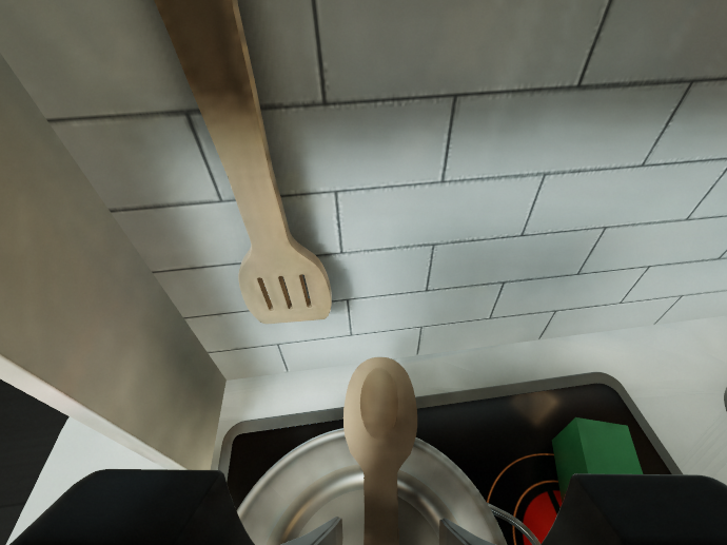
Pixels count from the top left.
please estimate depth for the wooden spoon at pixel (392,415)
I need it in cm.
16.4
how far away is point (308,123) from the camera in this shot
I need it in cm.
13.3
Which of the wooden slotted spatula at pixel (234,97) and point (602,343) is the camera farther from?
point (602,343)
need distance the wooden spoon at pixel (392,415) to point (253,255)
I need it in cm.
10.0
